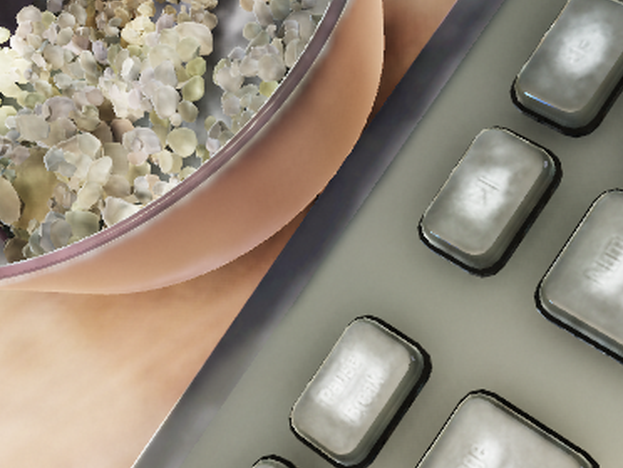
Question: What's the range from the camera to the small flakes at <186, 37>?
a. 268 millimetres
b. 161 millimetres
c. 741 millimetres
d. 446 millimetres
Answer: b

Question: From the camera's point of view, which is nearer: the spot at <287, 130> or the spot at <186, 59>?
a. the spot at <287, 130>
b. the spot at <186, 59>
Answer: a

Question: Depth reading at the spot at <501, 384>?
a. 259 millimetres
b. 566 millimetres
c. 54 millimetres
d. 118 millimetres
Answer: d

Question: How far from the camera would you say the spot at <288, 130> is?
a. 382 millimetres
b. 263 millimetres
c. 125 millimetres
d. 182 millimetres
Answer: c

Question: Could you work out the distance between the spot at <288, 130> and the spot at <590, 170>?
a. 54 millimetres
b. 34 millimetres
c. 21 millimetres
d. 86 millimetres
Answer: b

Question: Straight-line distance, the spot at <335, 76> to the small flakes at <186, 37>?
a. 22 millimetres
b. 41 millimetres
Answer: b

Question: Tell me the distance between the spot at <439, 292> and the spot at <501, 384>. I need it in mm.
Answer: 12 millimetres

